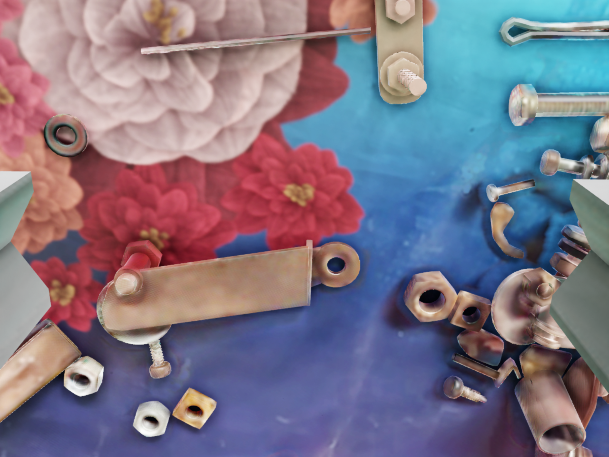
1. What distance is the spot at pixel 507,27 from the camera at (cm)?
20.1
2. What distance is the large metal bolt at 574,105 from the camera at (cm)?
20.3
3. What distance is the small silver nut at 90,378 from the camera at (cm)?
24.5
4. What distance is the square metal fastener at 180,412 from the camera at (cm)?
25.4
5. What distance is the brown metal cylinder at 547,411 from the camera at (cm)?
23.2
